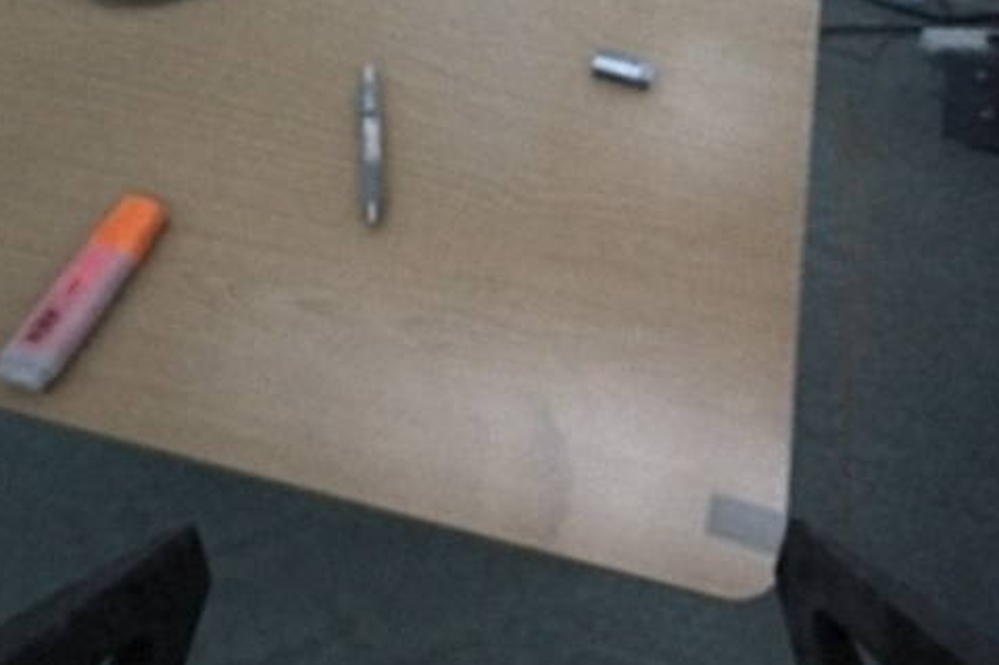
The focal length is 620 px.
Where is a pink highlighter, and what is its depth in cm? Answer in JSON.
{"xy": [92, 276], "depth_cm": 33.5}
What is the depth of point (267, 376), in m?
0.334
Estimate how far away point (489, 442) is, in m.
0.328
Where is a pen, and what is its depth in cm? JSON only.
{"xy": [372, 196], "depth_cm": 38.3}
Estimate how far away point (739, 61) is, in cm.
49.4
